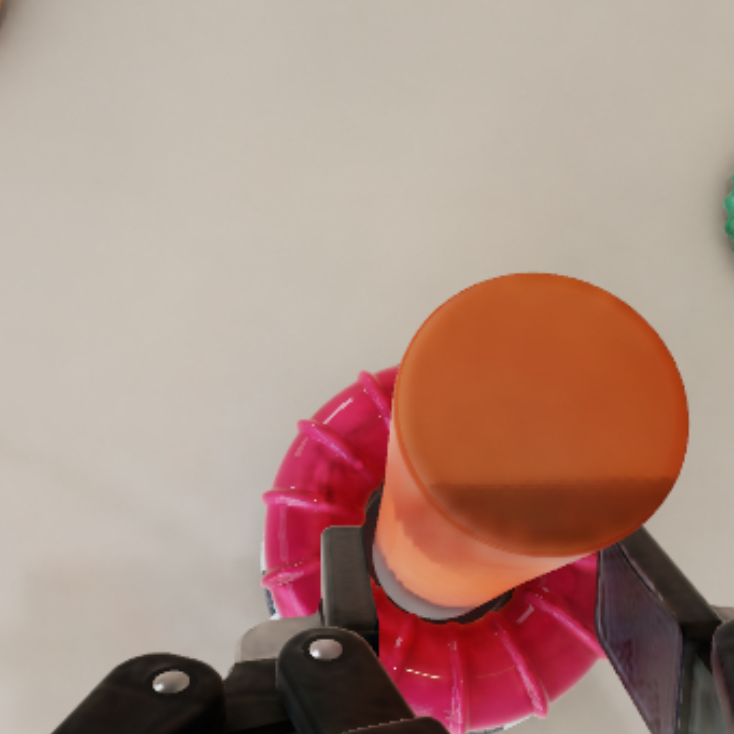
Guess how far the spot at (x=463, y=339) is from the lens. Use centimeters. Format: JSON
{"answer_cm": 13.5}

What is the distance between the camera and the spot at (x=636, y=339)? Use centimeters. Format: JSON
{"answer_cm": 13.6}

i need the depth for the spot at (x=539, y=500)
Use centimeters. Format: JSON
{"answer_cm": 12.9}

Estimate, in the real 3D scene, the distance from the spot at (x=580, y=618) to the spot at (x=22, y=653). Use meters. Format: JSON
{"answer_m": 0.176}

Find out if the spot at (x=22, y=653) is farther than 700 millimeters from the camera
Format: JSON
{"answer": false}

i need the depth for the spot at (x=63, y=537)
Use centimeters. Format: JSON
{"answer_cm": 31.5}

